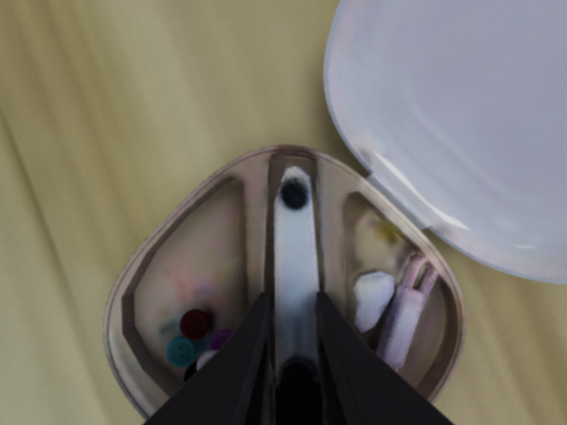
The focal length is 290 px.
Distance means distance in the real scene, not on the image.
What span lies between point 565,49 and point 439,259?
0.224ft

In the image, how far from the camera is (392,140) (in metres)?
0.112

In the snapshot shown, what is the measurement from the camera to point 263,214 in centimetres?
10.7

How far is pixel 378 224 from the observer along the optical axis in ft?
0.376

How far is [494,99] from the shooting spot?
0.273ft

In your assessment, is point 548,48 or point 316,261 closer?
point 548,48

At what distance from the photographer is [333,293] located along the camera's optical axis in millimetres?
105

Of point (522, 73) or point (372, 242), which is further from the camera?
point (372, 242)

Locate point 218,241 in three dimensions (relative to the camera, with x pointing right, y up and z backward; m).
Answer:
(-0.025, -0.011, -0.116)

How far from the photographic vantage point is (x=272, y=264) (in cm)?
11.5

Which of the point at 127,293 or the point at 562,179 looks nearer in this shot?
the point at 562,179

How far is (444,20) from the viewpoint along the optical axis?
0.259 ft

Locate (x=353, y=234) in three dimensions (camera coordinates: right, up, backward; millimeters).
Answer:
(28, -9, -115)

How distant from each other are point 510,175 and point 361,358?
0.257ft

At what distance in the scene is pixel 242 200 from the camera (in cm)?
11.6

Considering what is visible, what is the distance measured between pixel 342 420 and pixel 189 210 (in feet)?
0.277
